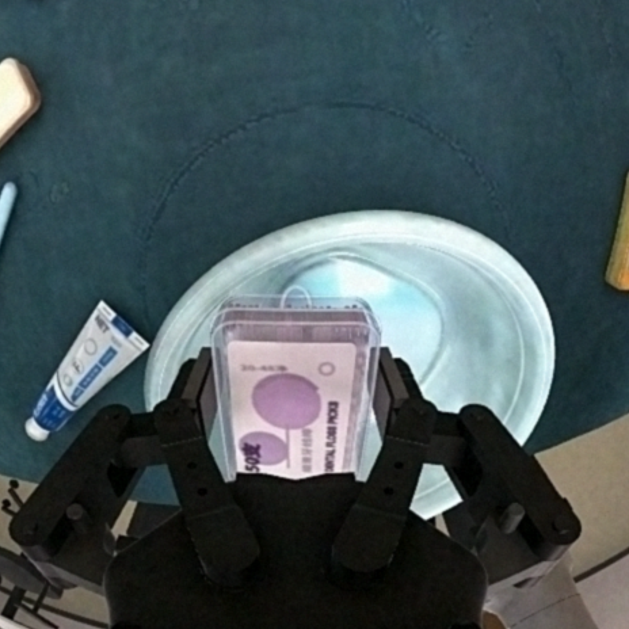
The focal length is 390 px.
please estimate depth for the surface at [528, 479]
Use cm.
8.8
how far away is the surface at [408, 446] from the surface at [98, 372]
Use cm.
28.4
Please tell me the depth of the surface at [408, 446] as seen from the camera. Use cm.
9.8
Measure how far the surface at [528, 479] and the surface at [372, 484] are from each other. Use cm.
4.3
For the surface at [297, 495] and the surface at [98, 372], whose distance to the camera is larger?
surface at [98, 372]
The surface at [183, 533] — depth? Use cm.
7.7
